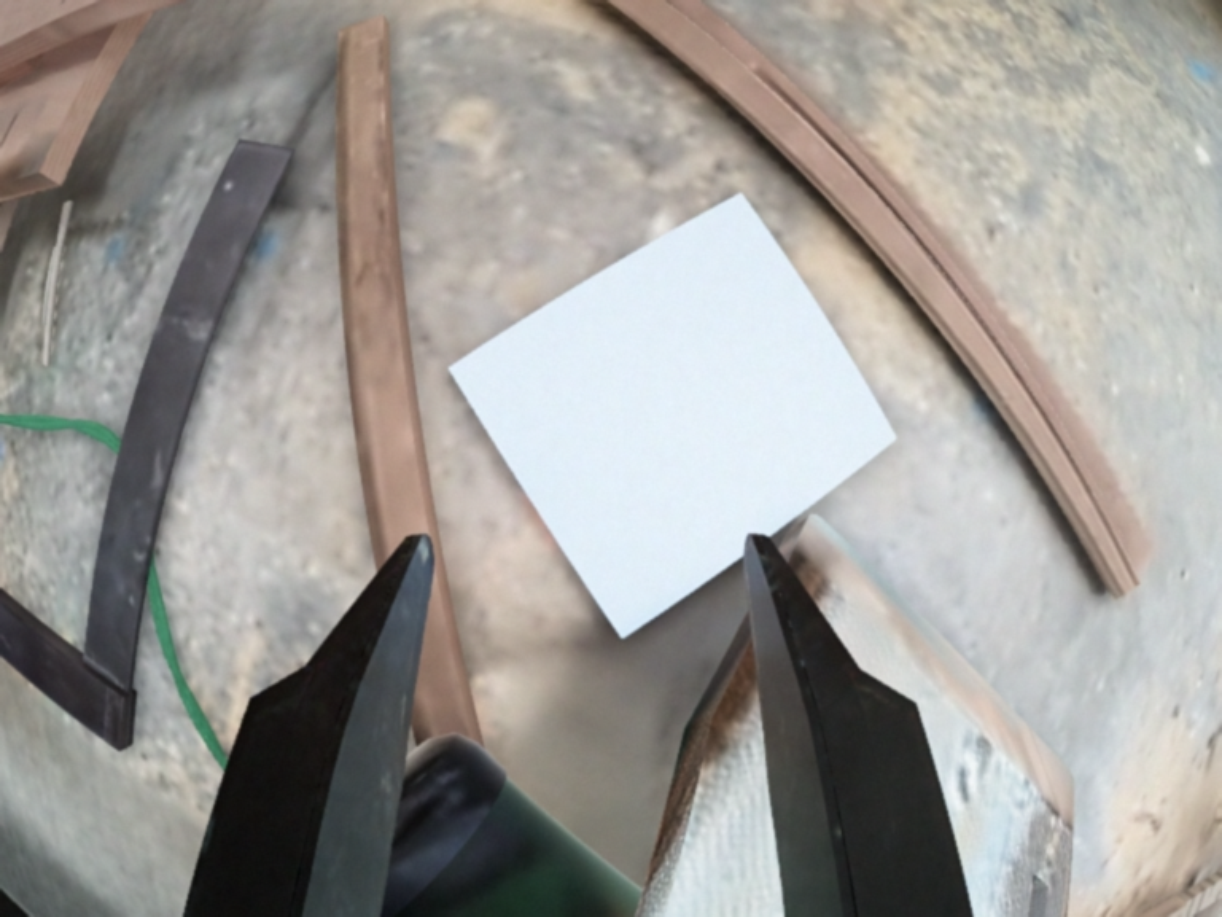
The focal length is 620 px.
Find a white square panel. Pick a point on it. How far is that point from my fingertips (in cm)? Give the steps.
Where the fingertips would meet: pixel (587, 542), depth ≈ 9.0 cm
White square panel: pixel (712, 451), depth ≈ 22.5 cm
Ahead = object depth − fingertip depth = 22.5 − 9.0 = 13.5 cm
Right of the fingertips ≈ 4.0 cm
Down from the fingertips ≈ -1.5 cm
Distance = √(ahead² + right² + down²) = √(13.5² + 4.0² + (-1.5)²) = 14.2 cm
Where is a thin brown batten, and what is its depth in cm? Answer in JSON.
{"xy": [379, 285], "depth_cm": 23.2}
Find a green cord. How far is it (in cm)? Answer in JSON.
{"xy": [215, 749], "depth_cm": 22.6}
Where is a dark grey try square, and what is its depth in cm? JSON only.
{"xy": [121, 586], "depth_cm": 22.5}
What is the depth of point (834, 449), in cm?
22.7
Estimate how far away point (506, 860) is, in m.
0.137
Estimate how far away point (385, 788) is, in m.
0.063
